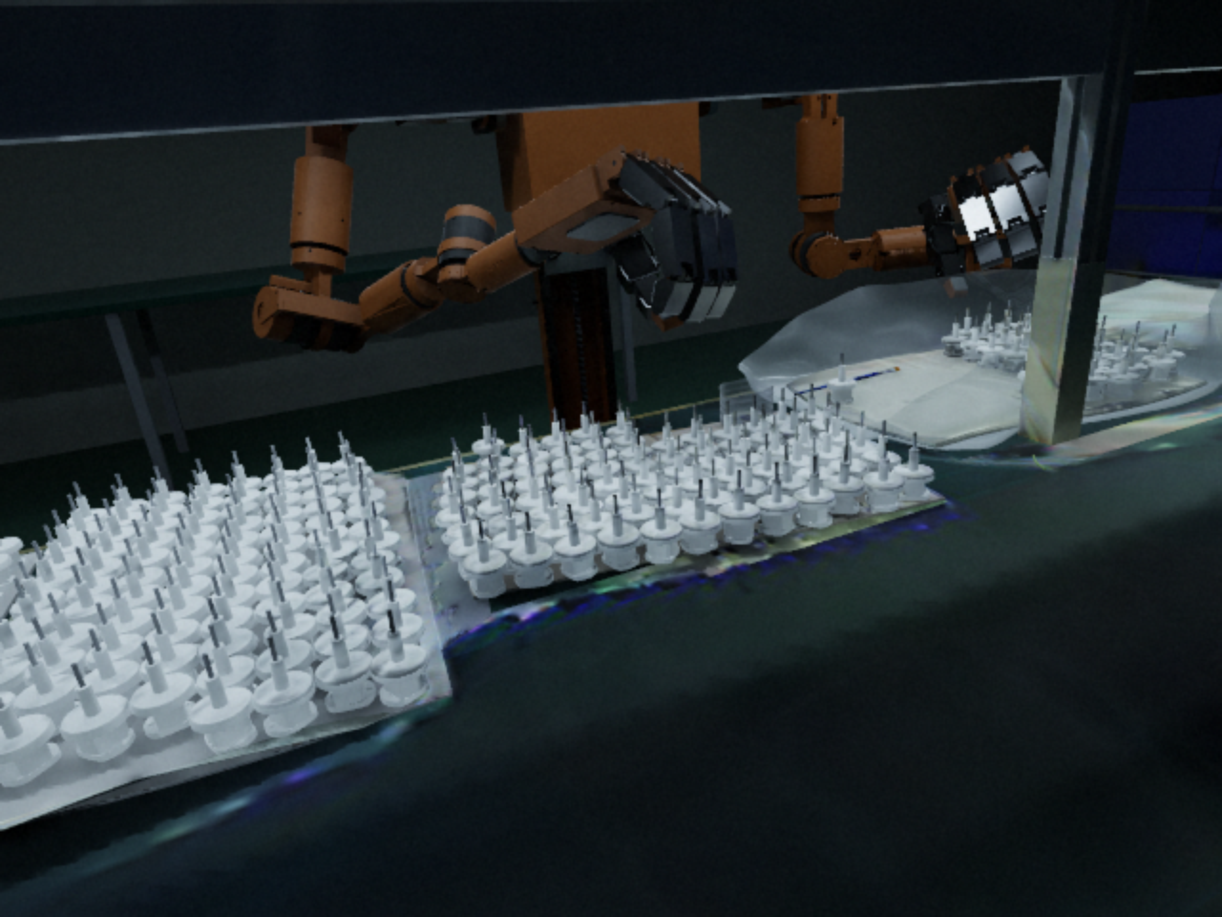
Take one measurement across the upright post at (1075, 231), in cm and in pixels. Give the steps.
Real size ≈ 34.6 cm
Edges: (1043, 443), (1099, 74)
Size in the image = sqrt((1099 - 1043)^2 + (443 - 74)^2) = 373 px
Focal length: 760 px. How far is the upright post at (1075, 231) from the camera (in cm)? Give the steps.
Distance from the camera = focal length * real size / size in the image = 760 * 34.6 / 373 = 70.5 cm
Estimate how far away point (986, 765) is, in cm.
40.3
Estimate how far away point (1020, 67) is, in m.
0.627
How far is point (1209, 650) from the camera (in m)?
0.474
